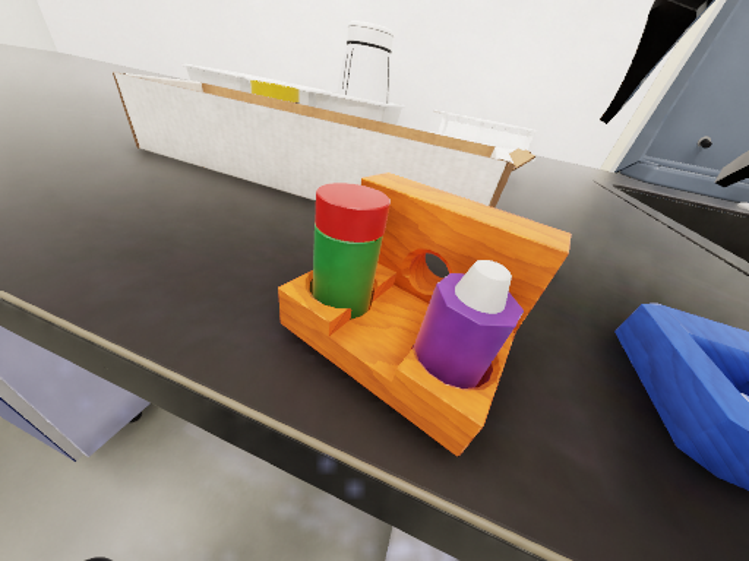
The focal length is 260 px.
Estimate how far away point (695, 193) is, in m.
0.56
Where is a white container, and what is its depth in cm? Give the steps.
Pixel: (359, 31)
Edges: (348, 31), (393, 40)
Size in pixels = sqrt((393 - 348)^2 + (40 - 31)^2) = 46 px
Actual size ≈ 9.1 cm
Distance from the camera = focal length * actual size / size in pixels = 260 * 9.1 / 46 = 51.4 cm
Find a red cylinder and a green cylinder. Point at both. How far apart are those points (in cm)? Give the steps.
Red cylinder: at (356, 214), depth ≈ 5.8 cm
Green cylinder: at (341, 288), depth ≈ 7.0 cm
Difference across the image ≈ 1.7 cm
Depth difference = 7.0 - 5.8 = 1.2 cm
Straight-line distance = sqrt(difference across the image^2 + depth difference^2) = sqrt(1.7^2 + 1.2^2) = 2.1 cm
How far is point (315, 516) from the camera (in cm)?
71.7
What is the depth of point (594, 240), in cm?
20.8
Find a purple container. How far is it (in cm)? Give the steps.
Pixel: (457, 332)
Edges: (431, 297), (502, 343)
Size in pixels = sqrt((502 - 431)^2 + (343 - 297)^2) = 85 px
Actual size ≈ 1.7 cm
Distance from the camera = focal length * actual size / size in pixels = 260 * 1.7 / 85 = 5.2 cm
